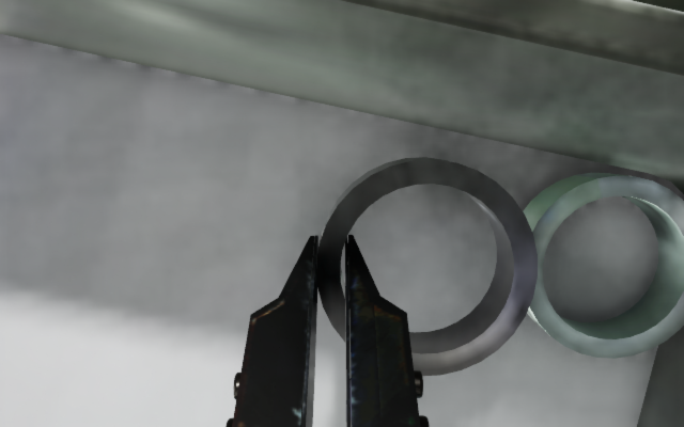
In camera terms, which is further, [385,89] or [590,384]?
[590,384]

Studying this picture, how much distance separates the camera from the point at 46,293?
0.595ft

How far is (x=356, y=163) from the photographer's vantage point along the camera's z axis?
6.97 inches

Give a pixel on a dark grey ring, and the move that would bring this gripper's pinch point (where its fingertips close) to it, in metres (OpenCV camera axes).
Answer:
(513,236), offset (0.043, -0.001, -0.011)

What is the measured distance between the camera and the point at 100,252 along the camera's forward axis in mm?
180

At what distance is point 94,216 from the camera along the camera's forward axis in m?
0.18

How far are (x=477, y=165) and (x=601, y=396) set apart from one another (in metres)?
0.09

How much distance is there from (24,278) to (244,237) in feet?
0.23

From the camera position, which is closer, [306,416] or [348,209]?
[306,416]

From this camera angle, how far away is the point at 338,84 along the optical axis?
0.13 metres

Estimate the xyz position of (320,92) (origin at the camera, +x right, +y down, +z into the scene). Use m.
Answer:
(-0.006, -0.031, 0.152)

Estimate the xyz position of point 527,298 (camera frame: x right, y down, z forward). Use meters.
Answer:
(0.044, 0.020, 0.140)

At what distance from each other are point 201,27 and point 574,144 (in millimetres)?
98

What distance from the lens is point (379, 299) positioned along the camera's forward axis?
119 mm

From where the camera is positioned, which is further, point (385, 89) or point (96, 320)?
point (96, 320)

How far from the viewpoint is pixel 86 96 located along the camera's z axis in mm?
174

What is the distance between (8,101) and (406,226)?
125mm

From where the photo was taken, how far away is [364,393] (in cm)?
10.0
